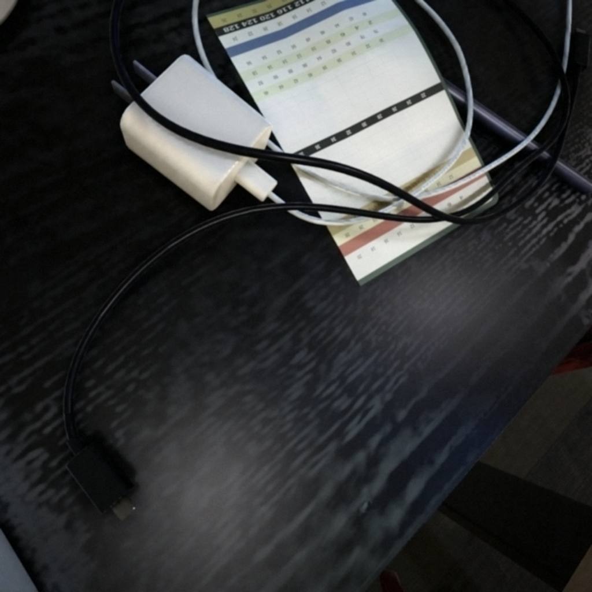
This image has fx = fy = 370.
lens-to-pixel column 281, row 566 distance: 0.15 m
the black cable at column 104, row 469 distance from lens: 0.13 m
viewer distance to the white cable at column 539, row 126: 0.21 m
